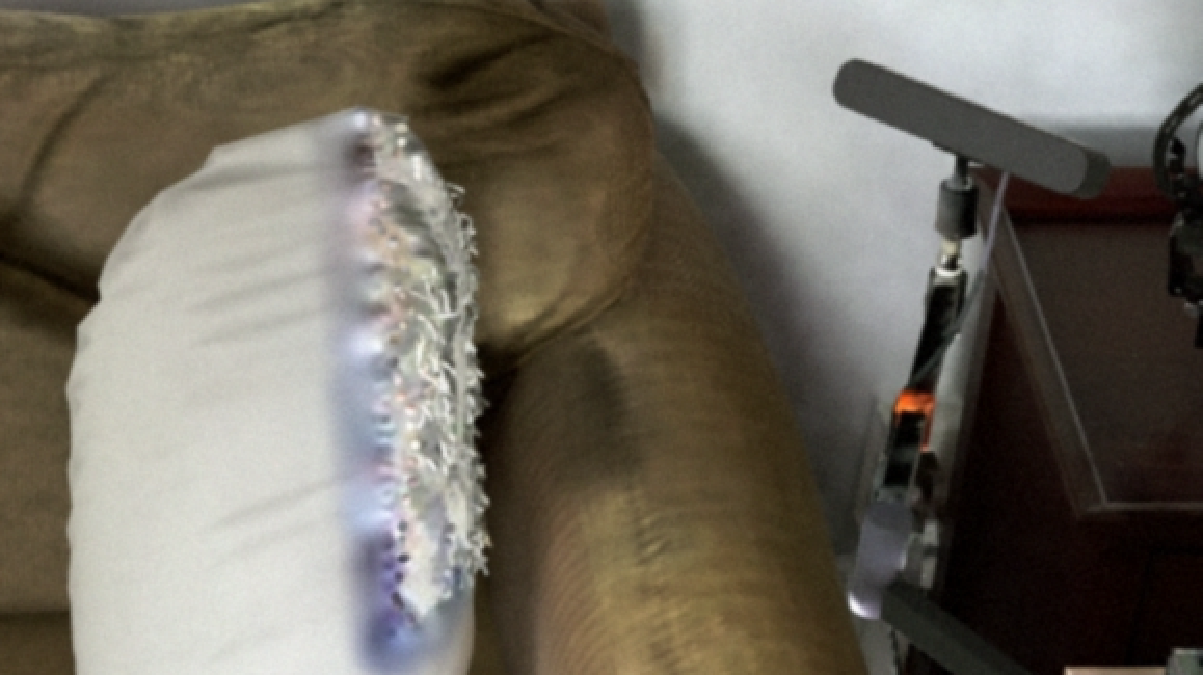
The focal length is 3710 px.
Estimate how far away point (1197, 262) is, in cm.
285.3
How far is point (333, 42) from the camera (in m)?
2.665
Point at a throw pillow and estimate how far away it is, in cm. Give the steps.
Location: (266, 424)
Opposite edges: (68, 467), (479, 461)
Size in pixels = √((479 − 68)² + (467 − 461)²) = 411 px
Physical size ≈ 28.9 cm
Distance = focal length × physical size / size in pixels = 3710 × 28.9 / 411 = 260.9 cm
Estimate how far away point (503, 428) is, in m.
2.647
